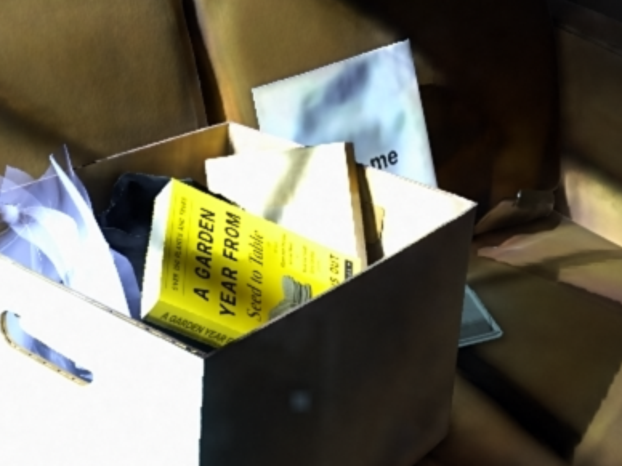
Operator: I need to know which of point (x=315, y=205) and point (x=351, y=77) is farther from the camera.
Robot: point (x=351, y=77)
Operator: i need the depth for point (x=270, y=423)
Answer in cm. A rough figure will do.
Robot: 81
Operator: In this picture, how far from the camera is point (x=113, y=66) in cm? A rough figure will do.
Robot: 108
